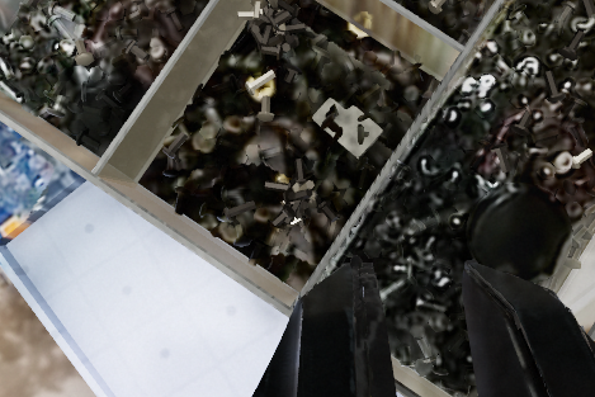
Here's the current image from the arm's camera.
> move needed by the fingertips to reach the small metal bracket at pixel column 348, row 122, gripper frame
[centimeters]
1.1 left, 1.2 up, 4.0 forward
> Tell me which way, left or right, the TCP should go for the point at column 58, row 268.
left
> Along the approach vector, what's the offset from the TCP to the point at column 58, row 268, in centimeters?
3.5
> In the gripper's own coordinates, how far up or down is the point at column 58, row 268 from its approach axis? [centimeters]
2.5 down
